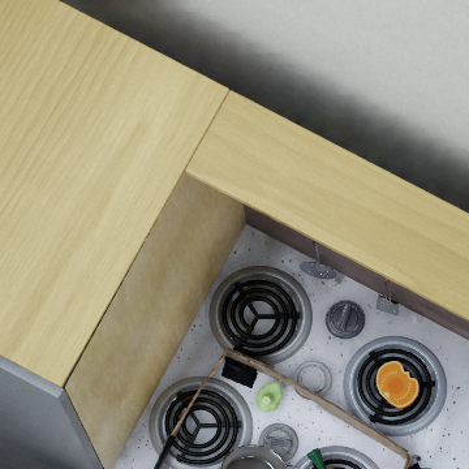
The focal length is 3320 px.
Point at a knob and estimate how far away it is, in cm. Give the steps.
Location: (340, 326)
Edge pixels: (325, 319), (364, 319)
Size in pixels = 364 − 325 = 39 px
Real size ≈ 5.2 cm
Depth = focal length × real size ÷ size in pixels = 3320 × 5.2 ÷ 39 = 442.7 cm
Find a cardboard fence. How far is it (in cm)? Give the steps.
Location: (348, 416)
Edge pixels: (244, 354), (392, 445)
Size in pixels = √((392 − 244)² + (445 − 354)²) = 174 px
Real size ≈ 23.2 cm
Depth = focal length × real size ÷ size in pixels = 3320 × 23.2 ÷ 174 = 442.7 cm
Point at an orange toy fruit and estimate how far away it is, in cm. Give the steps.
Location: (396, 395)
Edge pixels: (379, 367), (412, 401)
Size in pixels = √((412 − 379)² + (401 − 367)²) = 47 px
Real size ≈ 6.6 cm
Depth = focal length × real size ÷ size in pixels = 3320 × 6.6 ÷ 47 = 466.2 cm
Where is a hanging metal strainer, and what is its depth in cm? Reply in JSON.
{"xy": [319, 274], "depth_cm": 445.9}
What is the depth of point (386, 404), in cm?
444.0
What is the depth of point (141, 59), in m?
3.870
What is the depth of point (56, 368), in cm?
378.5
